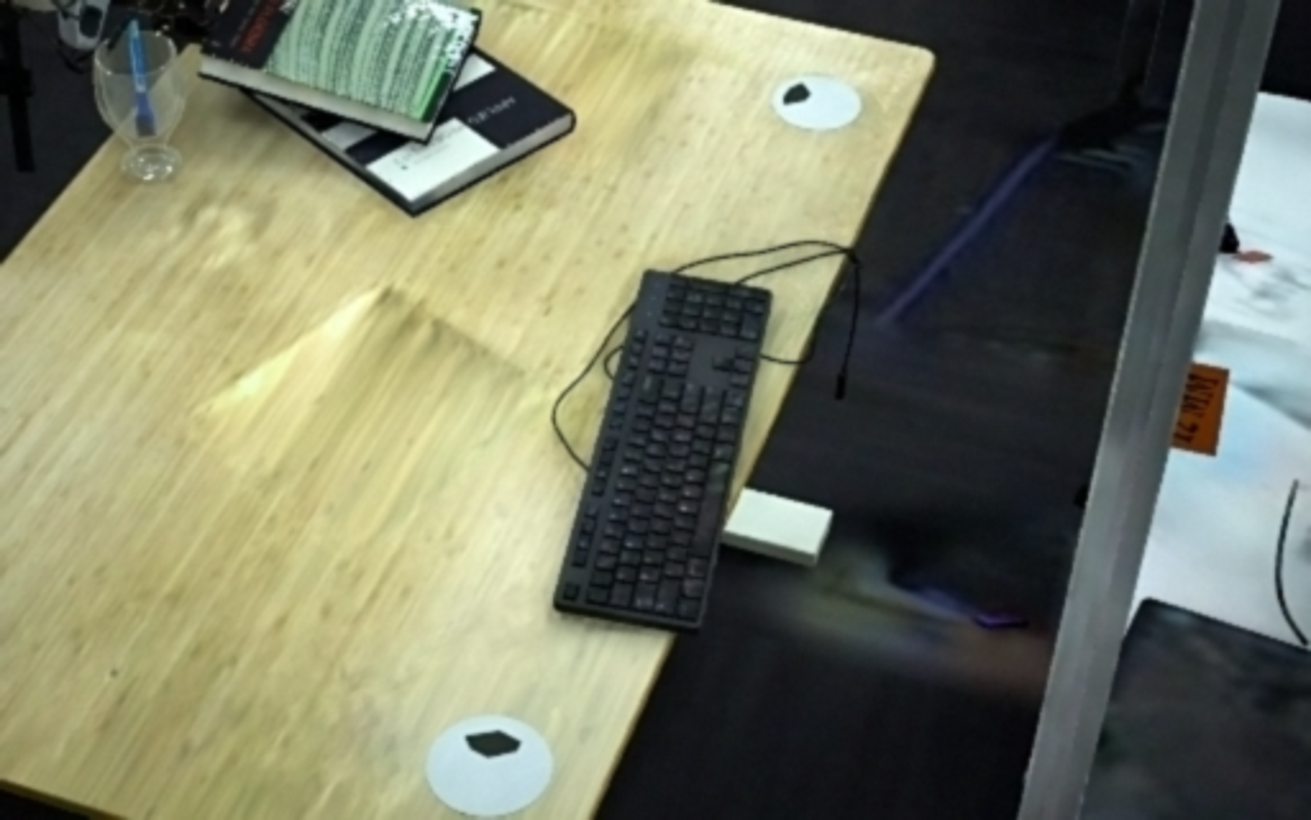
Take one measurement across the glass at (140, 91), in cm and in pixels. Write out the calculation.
True size ≈ 15.0 cm
Endpoints: (140, 30), (140, 181)
Size in pixels = 181 - 30 = 151 px
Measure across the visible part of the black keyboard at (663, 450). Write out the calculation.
True size ≈ 12.6 cm
Endpoints: (596, 436), (736, 466)
Size in pixels = sqrt((736 - 596)^2 + (466 - 436)^2) = 143 px
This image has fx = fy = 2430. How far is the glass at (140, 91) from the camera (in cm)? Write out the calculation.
Distance from the camera = focal length * true size / size in pixels = 2430 * 15.0 / 151 = 241.4 cm
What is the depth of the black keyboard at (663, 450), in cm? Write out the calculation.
Distance from the camera = focal length * true size / size in pixels = 2430 * 12.6 / 143 = 214.1 cm
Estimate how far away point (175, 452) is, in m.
2.147
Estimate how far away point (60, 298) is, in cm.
229.2
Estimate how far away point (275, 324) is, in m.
2.273
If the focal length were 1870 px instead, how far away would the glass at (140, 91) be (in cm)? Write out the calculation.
Distance from the camera = focal length * true size / size in pixels = 1870 * 15.0 / 151 = 185.8 cm
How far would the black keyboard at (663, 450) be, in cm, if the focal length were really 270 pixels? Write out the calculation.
Distance from the camera = focal length * true size / size in pixels = 270 * 12.6 / 143 = 23.8 cm
